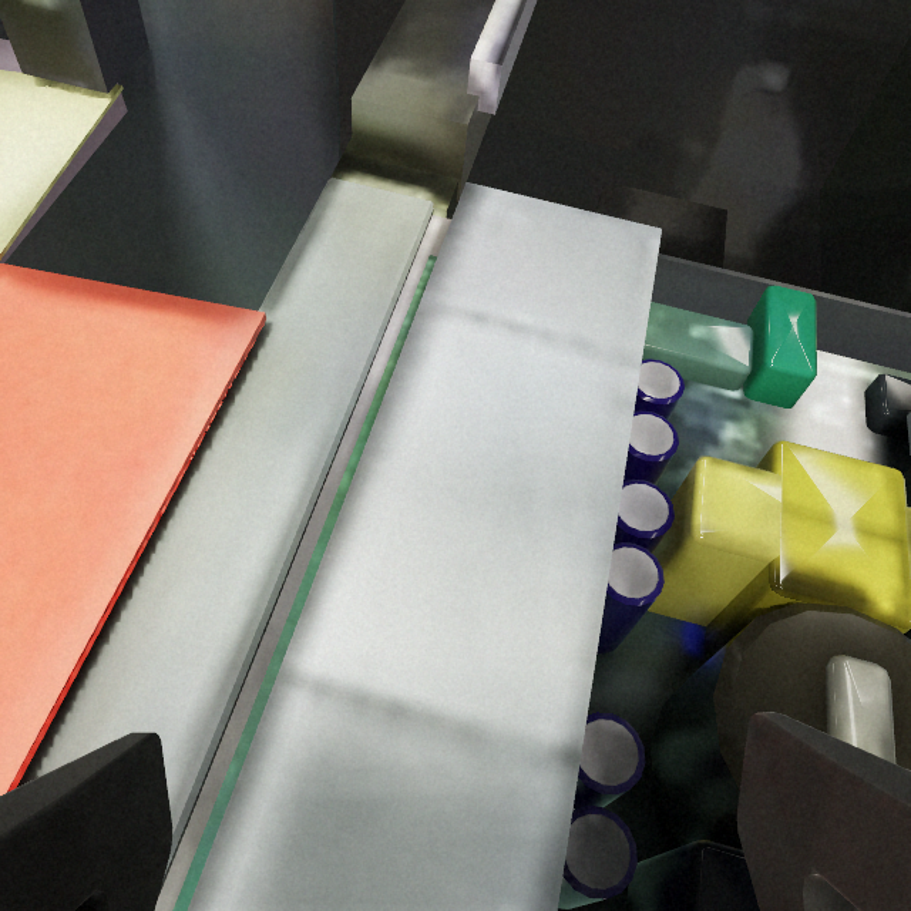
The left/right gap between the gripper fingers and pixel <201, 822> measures 6 cm to the left.
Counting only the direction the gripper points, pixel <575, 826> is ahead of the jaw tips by 6 cm.
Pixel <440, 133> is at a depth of 30 cm.
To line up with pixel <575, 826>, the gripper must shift right.
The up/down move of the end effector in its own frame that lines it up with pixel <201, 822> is 8 cm down.
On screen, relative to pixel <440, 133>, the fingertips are lower.
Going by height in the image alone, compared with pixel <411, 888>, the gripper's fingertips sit higher.
